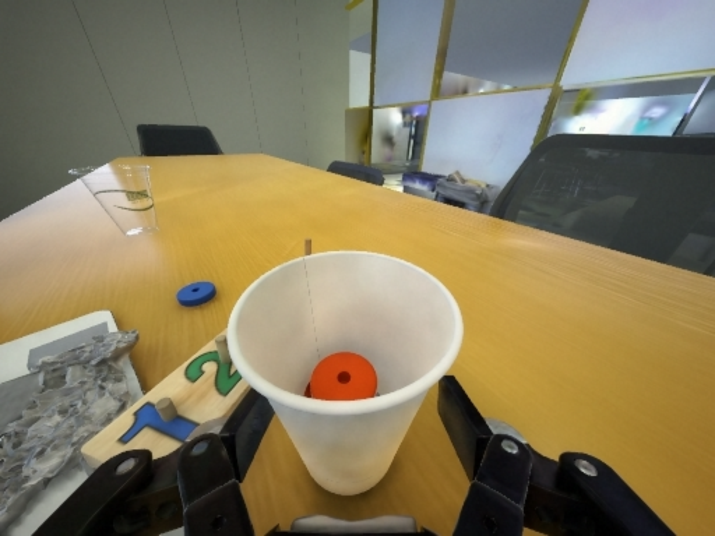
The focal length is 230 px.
Comparing how far the blue disc at (201, 295) and the spot at pixel (320, 265) are from the camera, the farther is the blue disc at (201, 295).
The spot at pixel (70, 210) has a depth from the camera of 540mm.
From the viewpoint of this photo, the white cup at (360, 444) is 80mm away.
The camera sees the spot at pixel (327, 324) at a depth of 148mm.
Along the camera's viewing axis, the clear cup at (127, 198) is 377mm out.
